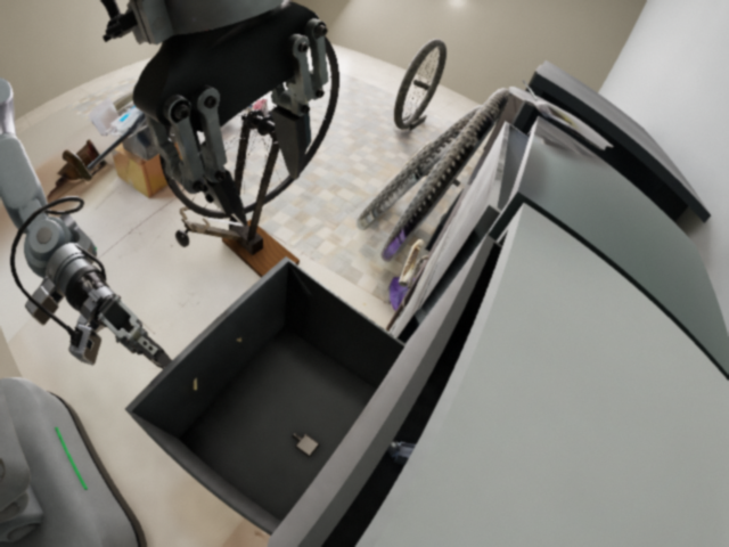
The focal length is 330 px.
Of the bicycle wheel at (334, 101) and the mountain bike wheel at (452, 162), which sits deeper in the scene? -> Of the bicycle wheel at (334, 101) and the mountain bike wheel at (452, 162), the one farther from the camera is the bicycle wheel.
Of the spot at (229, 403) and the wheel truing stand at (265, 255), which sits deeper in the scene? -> Of the spot at (229, 403) and the wheel truing stand at (265, 255), the one farther from the camera is the wheel truing stand at (265, 255).
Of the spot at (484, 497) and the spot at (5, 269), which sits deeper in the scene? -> Of the spot at (484, 497) and the spot at (5, 269), the one farther from the camera is the spot at (5, 269).
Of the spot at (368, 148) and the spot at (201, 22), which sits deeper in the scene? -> Of the spot at (368, 148) and the spot at (201, 22), the one farther from the camera is the spot at (368, 148).
